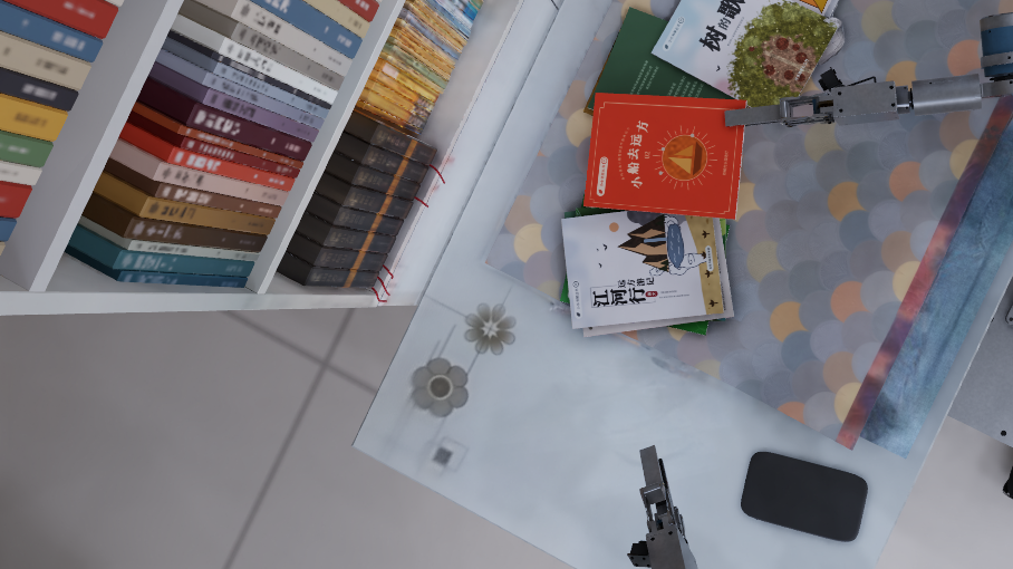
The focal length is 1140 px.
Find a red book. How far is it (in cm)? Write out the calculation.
Location: (664, 151)
Edges: (590, 146), (741, 160)
Span in pixels = √((741 − 590)² + (160 − 146)²) = 152 px
Physical span ≈ 21.9 cm
Depth = focal length × physical span / span in pixels = 1140 × 21.9 / 152 = 164.2 cm
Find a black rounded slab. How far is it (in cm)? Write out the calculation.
Location: (802, 494)
Edges: (745, 481), (863, 512)
Span in pixels = √((863 − 745)² + (512 − 481)²) = 122 px
Physical span ≈ 16.8 cm
Depth = focal length × physical span / span in pixels = 1140 × 16.8 / 122 = 157.0 cm
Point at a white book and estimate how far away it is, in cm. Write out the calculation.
Location: (671, 252)
Edges: (566, 273), (717, 257)
Span in pixels = √((717 − 566)² + (273 − 257)²) = 152 px
Physical span ≈ 22.1 cm
Depth = focal length × physical span / span in pixels = 1140 × 22.1 / 152 = 165.8 cm
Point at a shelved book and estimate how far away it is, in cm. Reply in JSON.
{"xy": [345, 145], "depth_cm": 134.7}
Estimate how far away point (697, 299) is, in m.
1.640
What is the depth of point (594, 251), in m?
1.674
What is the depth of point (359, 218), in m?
1.407
